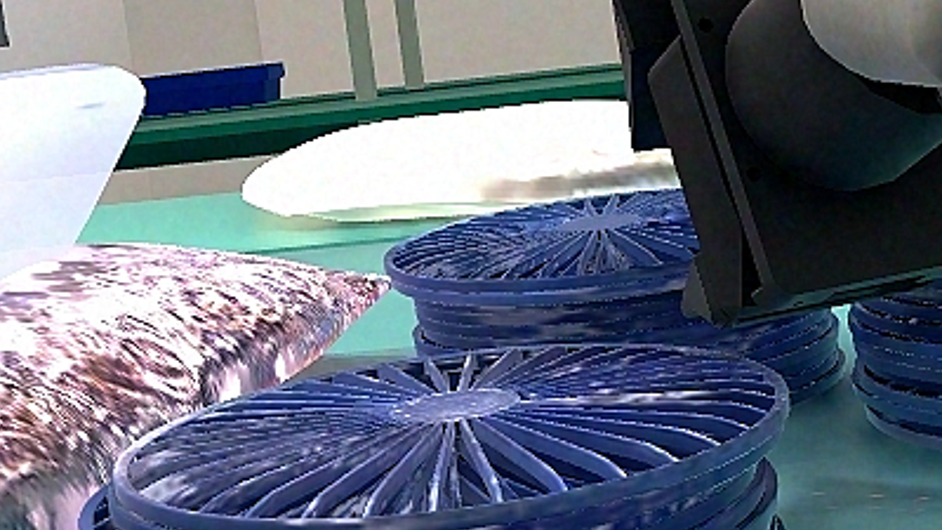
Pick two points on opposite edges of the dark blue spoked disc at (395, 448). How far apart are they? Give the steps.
Physical size ~ 14.1 cm
Edges: (113, 484), (788, 400)
Size in pixels = sqrt((788 - 113)**2 + (484 - 400)**2) = 680 px
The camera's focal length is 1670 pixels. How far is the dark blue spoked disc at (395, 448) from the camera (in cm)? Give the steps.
Depth = focal length * physical size / size in pixels = 1670 * 14.1 / 680 = 34.6 cm
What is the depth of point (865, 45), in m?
0.34
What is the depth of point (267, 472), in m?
0.34
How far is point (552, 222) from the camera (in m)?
0.57
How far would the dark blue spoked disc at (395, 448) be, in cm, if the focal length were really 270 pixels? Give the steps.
Depth = focal length * physical size / size in pixels = 270 * 14.1 / 680 = 5.6 cm
